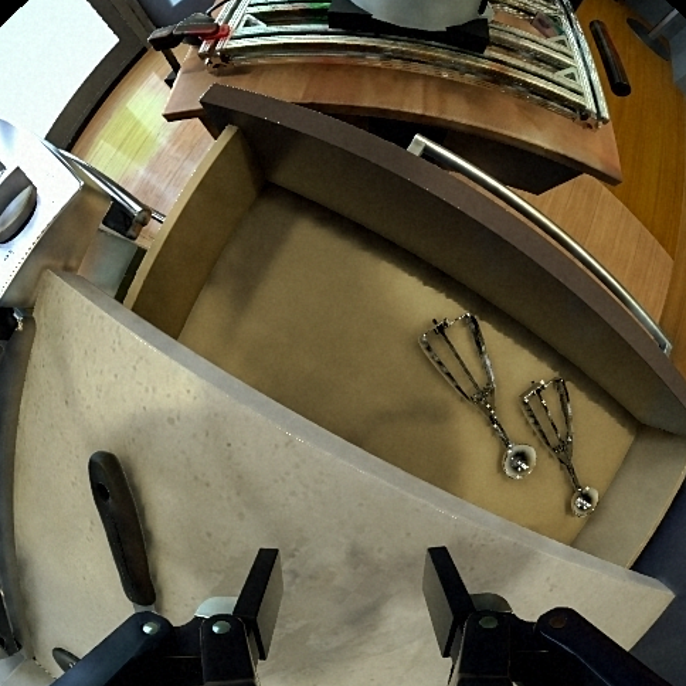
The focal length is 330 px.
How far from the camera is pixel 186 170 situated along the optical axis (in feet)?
3.515

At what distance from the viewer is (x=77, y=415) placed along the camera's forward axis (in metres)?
0.168

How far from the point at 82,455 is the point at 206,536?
10.2cm

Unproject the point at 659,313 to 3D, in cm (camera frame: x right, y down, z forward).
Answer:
(142.7, -16.4, 102.5)

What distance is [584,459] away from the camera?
1.120ft

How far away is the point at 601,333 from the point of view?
0.227 m

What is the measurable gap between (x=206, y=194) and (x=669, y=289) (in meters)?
1.823

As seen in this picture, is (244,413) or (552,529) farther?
(552,529)

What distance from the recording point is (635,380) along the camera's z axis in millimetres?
249

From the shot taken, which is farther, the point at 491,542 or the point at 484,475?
the point at 484,475

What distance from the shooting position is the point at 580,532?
339mm

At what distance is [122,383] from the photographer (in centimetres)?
16.6

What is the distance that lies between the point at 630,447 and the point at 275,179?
0.586m

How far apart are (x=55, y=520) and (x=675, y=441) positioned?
66.7 cm

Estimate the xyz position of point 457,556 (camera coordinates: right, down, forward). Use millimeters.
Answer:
(68, 126, 162)

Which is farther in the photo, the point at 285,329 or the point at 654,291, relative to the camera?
the point at 654,291

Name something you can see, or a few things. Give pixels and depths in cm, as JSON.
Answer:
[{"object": "silver cookie scoop", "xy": [518, 457], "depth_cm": 33.9}, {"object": "black spatula", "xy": [122, 550], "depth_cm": 15.0}, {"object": "range knob", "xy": [19, 194], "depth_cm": 14.1}]

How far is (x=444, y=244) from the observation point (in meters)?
0.278
